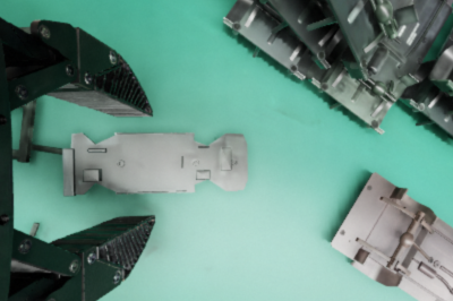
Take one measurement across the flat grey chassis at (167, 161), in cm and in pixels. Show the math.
True size ≈ 13.4 cm
Endpoints: (62, 165), (247, 158)
Size in the image = √((247 - 62)² + (165 - 158)²) = 185 px
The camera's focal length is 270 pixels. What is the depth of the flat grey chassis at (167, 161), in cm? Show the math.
Depth = focal length × true size / size in the image = 270 × 13.4 / 185 = 19.6 cm
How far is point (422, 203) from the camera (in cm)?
25.2
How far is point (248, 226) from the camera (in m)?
0.223
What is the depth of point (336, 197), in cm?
23.7
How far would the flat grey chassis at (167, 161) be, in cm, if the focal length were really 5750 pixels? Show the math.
Depth = focal length × true size / size in the image = 5750 × 13.4 / 185 = 416.5 cm
